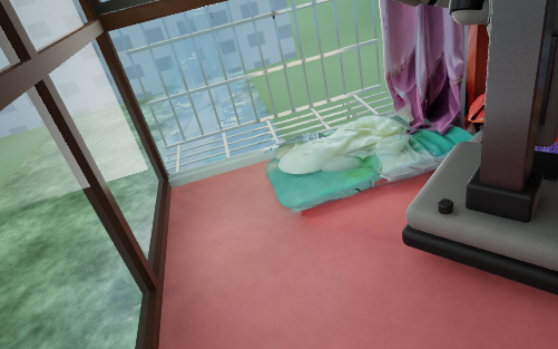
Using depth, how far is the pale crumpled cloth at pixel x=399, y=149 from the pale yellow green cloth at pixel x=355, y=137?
Approximately 0.7ft.
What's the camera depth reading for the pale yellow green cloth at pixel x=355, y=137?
Its depth is about 5.8ft.
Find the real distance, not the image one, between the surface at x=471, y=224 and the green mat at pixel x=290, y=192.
roughly 2.6ft
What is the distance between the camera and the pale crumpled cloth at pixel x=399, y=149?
5.4ft, roughly.
